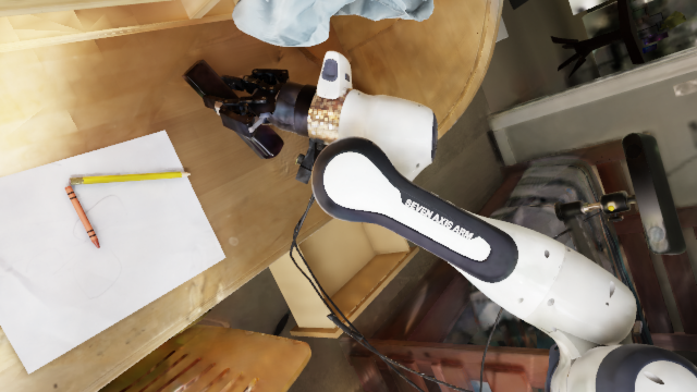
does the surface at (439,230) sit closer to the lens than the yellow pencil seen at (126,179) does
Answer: yes
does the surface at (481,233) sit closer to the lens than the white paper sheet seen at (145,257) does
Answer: yes
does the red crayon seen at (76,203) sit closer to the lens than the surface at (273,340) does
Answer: yes
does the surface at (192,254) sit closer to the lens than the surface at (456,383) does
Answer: yes
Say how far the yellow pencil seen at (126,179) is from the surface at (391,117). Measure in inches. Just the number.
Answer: 14.5
